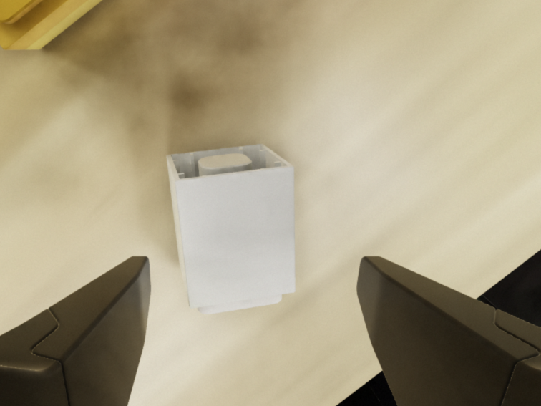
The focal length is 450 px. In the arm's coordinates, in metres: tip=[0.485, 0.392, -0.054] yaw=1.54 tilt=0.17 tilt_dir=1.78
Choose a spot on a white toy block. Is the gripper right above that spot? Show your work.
White toy block: pixel (222, 227)
Where the gripper would land: (241, 252)
Gap right in the picture ≈ -0.005 m
Gap up in the picture ≈ 0.008 m
Picture right, in the arm's axes = (cos(yaw), sin(yaw)) = (cos(1.54), sin(1.54)) = (0.031, 1.000)
Picture up, in the arm's axes = (-sin(yaw), cos(yaw)) = (-1.000, 0.031)
Move = gap right × picture right + gap up × picture up = -0.005 × (0.031, 1.000) + 0.008 × (-1.000, 0.031) = (-0.008, -0.005) m
Target = tip + move = (0.485, 0.392) + (-0.008, -0.005) = (0.477, 0.387) m
Length of the move = √((-0.008)² + (-0.005)²) = 0.009 m
Lined up (within 0.02 m)? 0.009 < 0.02, so yes
